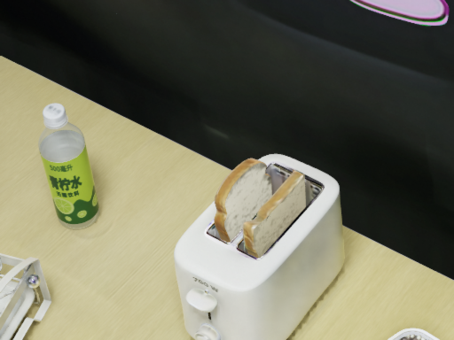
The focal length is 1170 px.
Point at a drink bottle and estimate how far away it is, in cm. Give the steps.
Position in the image: (72, 165)
Edges: (47, 178), (91, 168)
Size in the image = sqrt((91 - 47)^2 + (178 - 168)^2) = 45 px
True size: about 6.2 cm
Distance = focal length * true size / size in the image = 1170 * 6.2 / 45 = 161.2 cm
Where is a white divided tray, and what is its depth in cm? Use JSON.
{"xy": [428, 336], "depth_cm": 149.4}
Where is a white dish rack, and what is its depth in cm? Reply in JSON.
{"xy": [17, 292], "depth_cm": 151.8}
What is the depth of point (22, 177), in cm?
177.4
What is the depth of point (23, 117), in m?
1.867
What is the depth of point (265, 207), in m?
1.444
